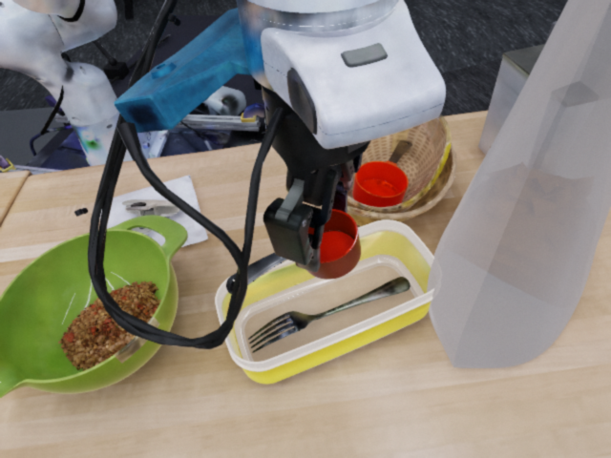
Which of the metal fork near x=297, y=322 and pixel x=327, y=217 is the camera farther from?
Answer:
The metal fork near x=297, y=322.
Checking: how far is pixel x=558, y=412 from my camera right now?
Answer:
399 millimeters.
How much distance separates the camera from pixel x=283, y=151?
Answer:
271 millimeters.
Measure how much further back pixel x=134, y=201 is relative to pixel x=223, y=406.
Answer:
188 millimeters.
